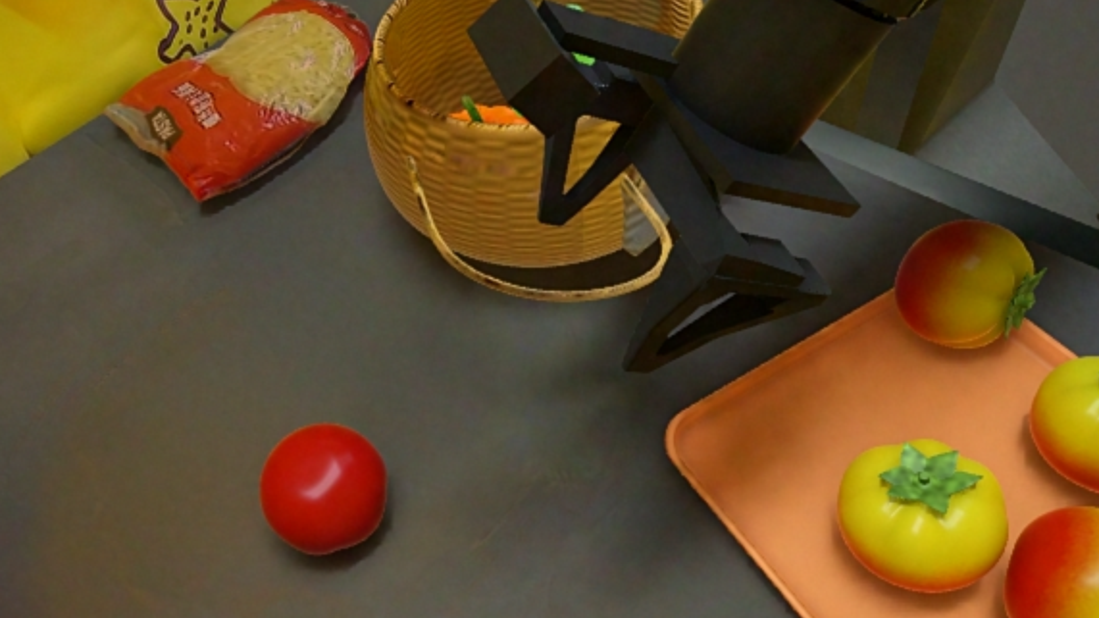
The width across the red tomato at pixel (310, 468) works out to 69 millimetres.
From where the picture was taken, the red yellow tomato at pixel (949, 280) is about 459 millimetres away.
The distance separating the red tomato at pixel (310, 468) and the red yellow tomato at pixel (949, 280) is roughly 356 millimetres.
